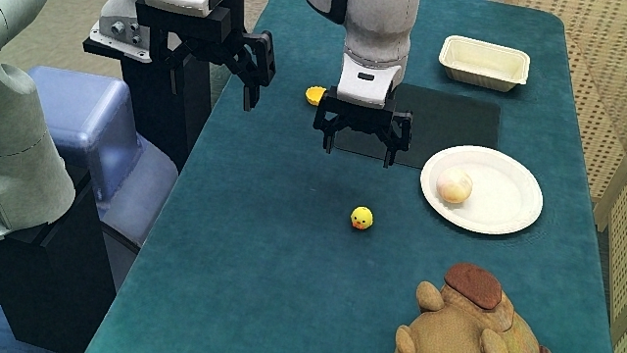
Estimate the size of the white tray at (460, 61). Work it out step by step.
Actual size ≈ 18.3 cm
Edges: (440, 53), (527, 75)
Size in the image = sqrt((527 - 440)^2 + (75 - 53)^2) = 90 px
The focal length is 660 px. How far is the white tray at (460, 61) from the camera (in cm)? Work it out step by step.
Distance = focal length * actual size / size in the image = 660 * 18.3 / 90 = 134.2 cm
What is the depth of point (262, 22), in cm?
151.4
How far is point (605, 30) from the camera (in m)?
1.698
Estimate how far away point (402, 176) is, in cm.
118.0
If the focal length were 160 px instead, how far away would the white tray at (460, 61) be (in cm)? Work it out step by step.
Distance = focal length * actual size / size in the image = 160 * 18.3 / 90 = 32.5 cm
